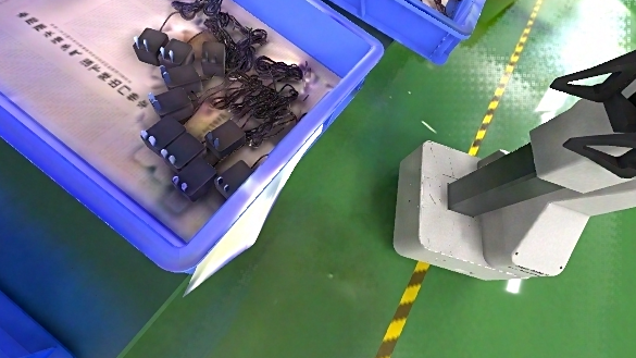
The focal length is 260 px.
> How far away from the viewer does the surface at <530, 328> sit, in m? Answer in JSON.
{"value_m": 1.232}
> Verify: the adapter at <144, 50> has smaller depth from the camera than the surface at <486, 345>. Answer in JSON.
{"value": true}
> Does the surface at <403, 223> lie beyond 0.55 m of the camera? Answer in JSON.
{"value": true}
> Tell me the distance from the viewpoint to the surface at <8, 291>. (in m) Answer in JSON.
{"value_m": 0.251}
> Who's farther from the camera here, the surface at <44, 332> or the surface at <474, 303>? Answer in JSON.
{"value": "surface at <474, 303>"}
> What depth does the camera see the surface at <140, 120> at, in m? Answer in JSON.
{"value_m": 0.349}
